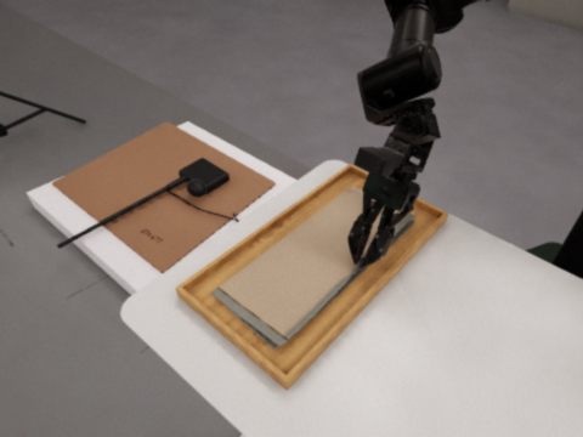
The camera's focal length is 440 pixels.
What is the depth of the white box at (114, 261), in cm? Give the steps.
Physical span ≈ 13.0 cm
Edges: (105, 271), (128, 246)
Span in the image = √((128 - 105)² + (271 - 246)²) = 34 px
Distance from the camera = focal length × physical span / span in the image = 440 × 13.0 / 34 = 168.2 cm
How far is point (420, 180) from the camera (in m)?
2.303
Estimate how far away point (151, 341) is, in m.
0.699
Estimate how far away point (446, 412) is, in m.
0.637
